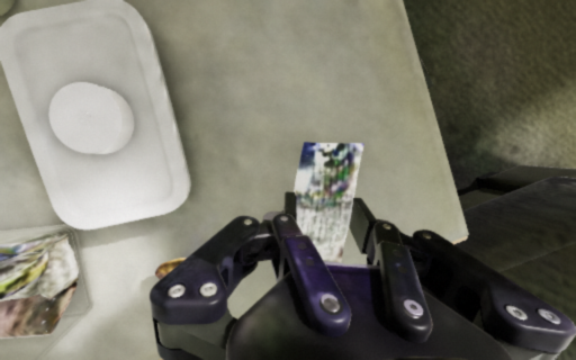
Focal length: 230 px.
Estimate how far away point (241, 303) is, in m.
0.237
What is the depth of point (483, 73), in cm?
66.4
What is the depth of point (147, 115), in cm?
18.0
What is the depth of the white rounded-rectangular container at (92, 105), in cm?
16.5
